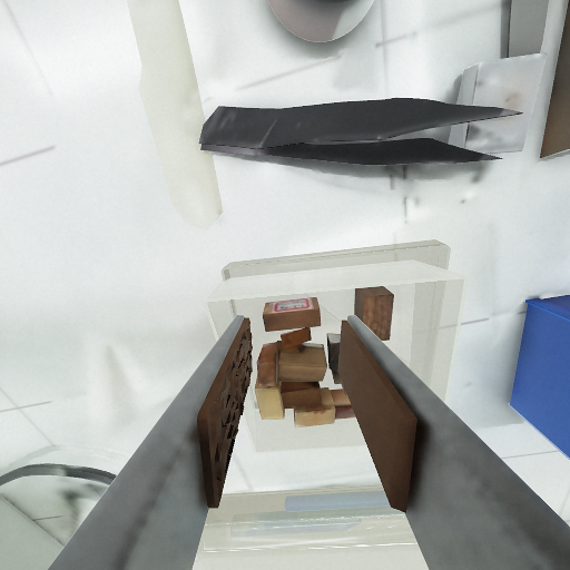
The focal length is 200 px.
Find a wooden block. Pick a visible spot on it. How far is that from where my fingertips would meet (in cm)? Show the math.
Where the fingertips would meet: at (296, 346), depth ≈ 8.7 cm
Wooden block: at (322, 418), depth ≈ 14.1 cm
Forward = object depth - fingertip depth = 14.1 - 8.7 = 5.4 cm
Right of the fingertips ≈ 2.1 cm
Down from the fingertips ≈ 6.7 cm
Total distance = sqrt(forward^2 + right^2 + down^2) = sqrt(5.4^2 + 2.1^2 + 6.7^2) = 8.9 cm
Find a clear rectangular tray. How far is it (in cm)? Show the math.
Location: (272, 265)
Opposite edges: (226, 265), (450, 254)
Size in the image = sqrt((450 - 226)^2 + (265 - 254)^2) = 224 px
Actual size ≈ 13.3 cm
Depth = focal length * actual size / size in the image = 200 * 13.3 / 224 = 11.9 cm
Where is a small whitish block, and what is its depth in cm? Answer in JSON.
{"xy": [509, 91], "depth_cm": 8.3}
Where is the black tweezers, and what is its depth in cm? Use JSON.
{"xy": [239, 137], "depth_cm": 9.9}
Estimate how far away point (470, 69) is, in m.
0.087
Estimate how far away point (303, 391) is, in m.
0.137
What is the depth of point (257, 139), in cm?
9.8
